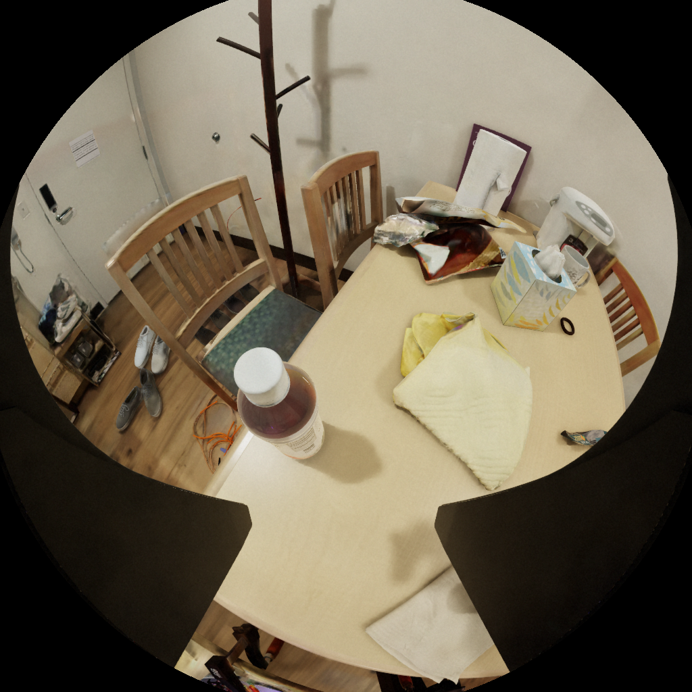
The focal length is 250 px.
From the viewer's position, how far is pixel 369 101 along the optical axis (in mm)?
636

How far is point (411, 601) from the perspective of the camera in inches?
7.40

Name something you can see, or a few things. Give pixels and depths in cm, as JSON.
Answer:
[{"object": "tissue box", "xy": [526, 288], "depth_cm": 35.3}, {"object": "food package", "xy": [443, 210], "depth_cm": 41.9}, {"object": "yellow towel", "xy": [440, 384], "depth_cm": 30.9}, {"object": "wooden chair", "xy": [254, 326], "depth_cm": 76.2}]

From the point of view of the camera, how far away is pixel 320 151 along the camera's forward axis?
90.6 cm

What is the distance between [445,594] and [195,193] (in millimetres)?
959

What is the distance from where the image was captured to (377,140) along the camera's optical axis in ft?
2.539

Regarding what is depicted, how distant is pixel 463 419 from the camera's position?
0.967 ft

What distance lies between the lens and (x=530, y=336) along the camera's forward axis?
1.374 feet

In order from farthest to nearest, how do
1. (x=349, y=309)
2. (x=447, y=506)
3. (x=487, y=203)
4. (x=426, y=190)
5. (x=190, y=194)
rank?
(x=426, y=190) → (x=487, y=203) → (x=190, y=194) → (x=349, y=309) → (x=447, y=506)

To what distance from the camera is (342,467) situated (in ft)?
0.971

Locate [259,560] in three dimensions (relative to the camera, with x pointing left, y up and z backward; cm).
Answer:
(10.8, -26.9, -22.2)

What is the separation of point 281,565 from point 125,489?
1.035 feet

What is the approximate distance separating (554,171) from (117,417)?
230.7cm

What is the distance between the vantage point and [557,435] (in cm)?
30.9

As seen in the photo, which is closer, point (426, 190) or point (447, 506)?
point (447, 506)

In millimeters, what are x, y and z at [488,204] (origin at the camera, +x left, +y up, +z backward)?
(-395, 393, -544)

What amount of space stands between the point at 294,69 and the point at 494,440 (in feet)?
4.547
